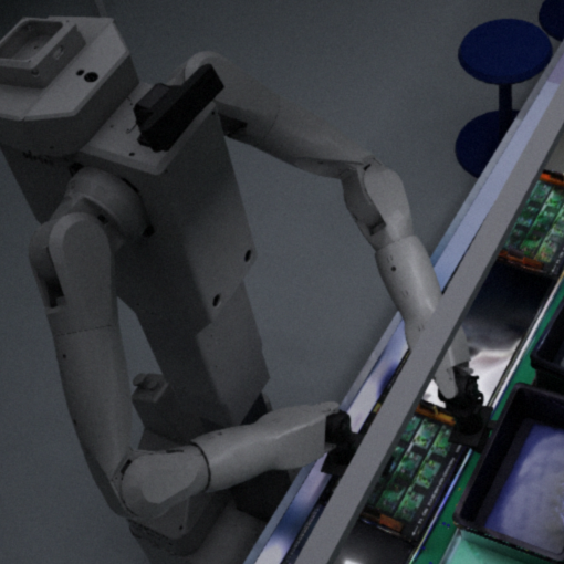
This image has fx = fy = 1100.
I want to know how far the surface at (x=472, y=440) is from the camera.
7.4 feet
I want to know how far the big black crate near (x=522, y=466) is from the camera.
6.8 feet
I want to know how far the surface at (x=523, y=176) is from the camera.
5.9 feet
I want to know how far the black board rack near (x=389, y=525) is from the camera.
7.6 feet
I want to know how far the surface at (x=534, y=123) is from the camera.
9.7 feet
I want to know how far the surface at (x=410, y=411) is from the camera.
5.1 feet
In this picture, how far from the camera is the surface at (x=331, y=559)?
4.7 feet
